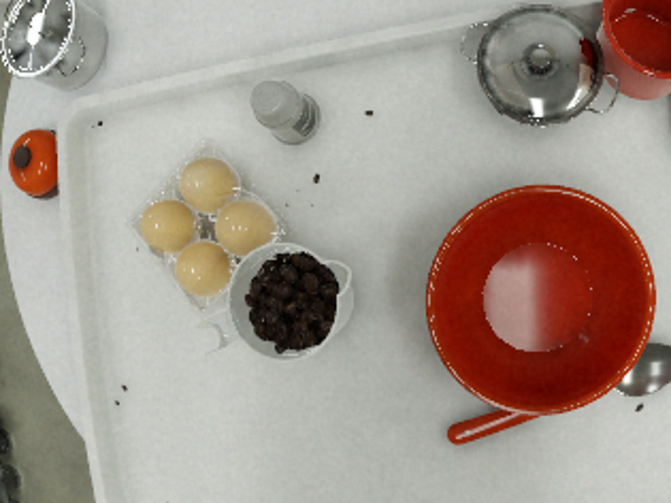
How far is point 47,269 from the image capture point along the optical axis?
0.601 m

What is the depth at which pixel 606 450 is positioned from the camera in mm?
462

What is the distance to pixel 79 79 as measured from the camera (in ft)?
1.913

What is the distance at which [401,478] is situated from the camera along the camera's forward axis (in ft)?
1.647

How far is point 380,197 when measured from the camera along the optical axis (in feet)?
1.689

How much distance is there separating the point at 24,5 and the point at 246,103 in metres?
0.256

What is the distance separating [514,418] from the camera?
0.471 m

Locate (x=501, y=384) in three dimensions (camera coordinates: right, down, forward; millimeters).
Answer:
(119, 99, 451)

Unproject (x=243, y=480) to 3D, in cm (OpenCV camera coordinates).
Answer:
(-8.1, 20.1, 53.6)

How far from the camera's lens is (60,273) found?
59.7 cm

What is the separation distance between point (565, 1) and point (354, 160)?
8.51 inches

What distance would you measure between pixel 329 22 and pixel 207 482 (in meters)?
0.422

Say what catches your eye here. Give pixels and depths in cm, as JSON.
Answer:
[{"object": "red mug", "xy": [659, 28], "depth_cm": 45.8}, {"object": "red bowl", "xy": [495, 316], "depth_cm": 48.5}]

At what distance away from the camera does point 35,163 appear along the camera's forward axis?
565 mm

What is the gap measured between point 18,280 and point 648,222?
59.5 centimetres
